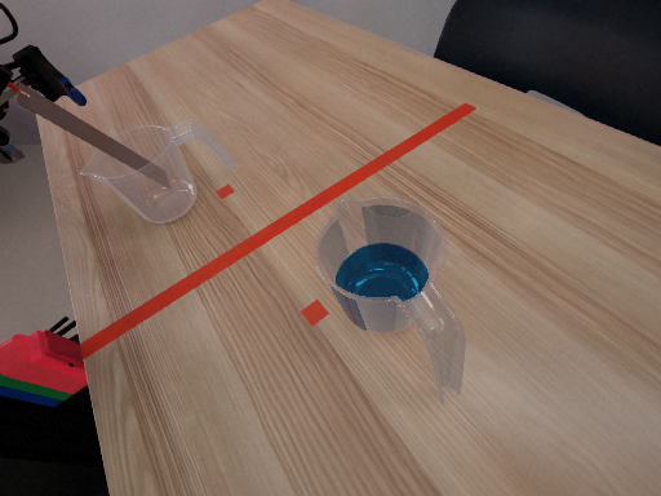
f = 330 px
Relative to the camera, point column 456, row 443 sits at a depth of 235 mm.
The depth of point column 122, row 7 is 1247 mm.
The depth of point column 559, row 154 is 372 mm.
